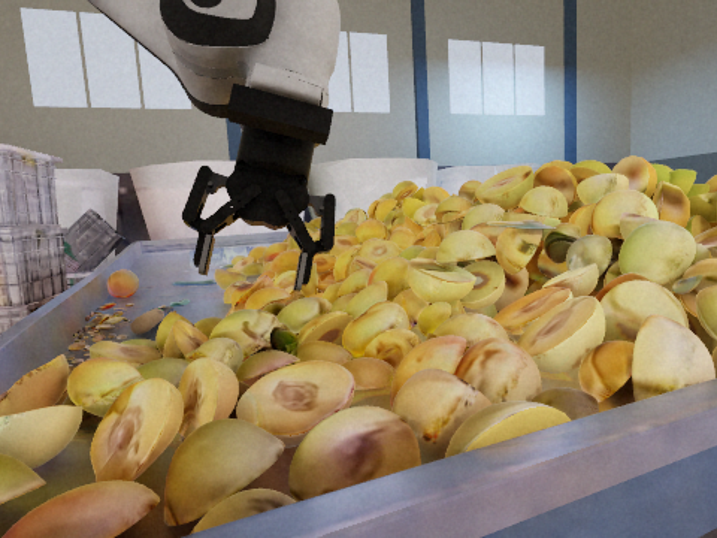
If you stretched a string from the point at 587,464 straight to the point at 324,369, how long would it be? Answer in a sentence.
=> The point at 587,464 and the point at 324,369 are 17.2 centimeters apart.
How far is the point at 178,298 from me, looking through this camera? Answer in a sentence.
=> The point at 178,298 appears at a camera distance of 87.3 centimeters.
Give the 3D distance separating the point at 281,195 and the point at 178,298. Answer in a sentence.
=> The straight-line distance between the point at 281,195 and the point at 178,298 is 48.7 centimeters.
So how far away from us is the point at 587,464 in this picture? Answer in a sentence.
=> The distance between the lens and the point at 587,464 is 16.9 centimeters.
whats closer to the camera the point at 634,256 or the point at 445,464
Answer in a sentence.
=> Between the point at 634,256 and the point at 445,464, the one more in the foreground is the point at 445,464.
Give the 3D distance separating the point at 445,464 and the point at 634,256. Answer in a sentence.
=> distance from the point at 445,464 to the point at 634,256 is roughly 27.0 centimeters
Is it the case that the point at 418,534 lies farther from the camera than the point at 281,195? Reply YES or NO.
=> NO
